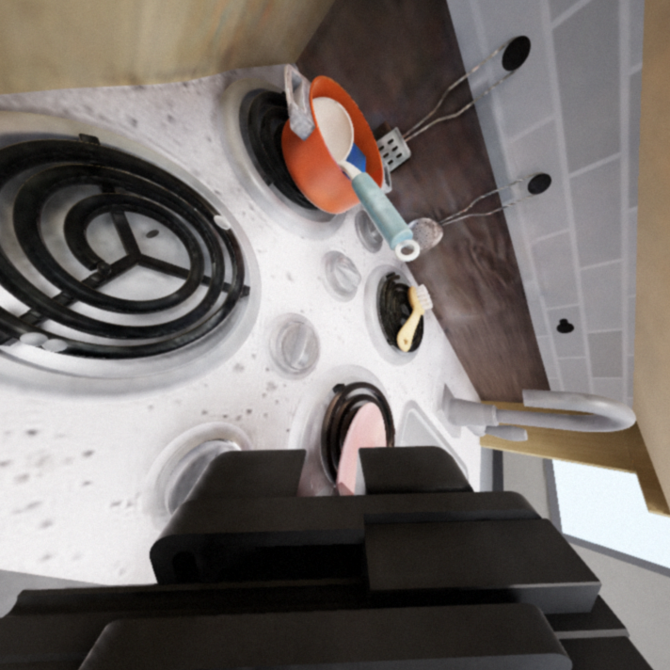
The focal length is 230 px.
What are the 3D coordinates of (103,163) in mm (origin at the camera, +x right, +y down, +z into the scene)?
(-109, -82, 109)

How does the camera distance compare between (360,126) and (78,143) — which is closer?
(78,143)

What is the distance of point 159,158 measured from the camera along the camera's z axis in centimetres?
12.5

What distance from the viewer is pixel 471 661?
0.024 meters

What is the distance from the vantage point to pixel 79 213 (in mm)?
98

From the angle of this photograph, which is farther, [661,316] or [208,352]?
[661,316]

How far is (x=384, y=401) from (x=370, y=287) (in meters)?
0.127

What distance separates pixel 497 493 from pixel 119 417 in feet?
0.491

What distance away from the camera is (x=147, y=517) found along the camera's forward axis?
0.115 m

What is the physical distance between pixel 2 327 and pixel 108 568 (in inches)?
4.25

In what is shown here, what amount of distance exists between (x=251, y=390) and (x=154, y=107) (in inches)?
7.30

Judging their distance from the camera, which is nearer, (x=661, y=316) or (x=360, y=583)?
(x=360, y=583)

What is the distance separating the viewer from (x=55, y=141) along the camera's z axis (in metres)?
0.095

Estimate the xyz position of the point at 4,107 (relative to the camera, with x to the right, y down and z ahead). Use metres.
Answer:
(-0.140, -0.098, 0.099)

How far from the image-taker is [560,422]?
278 mm

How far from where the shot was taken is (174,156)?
0.465 ft

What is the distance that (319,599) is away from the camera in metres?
0.034
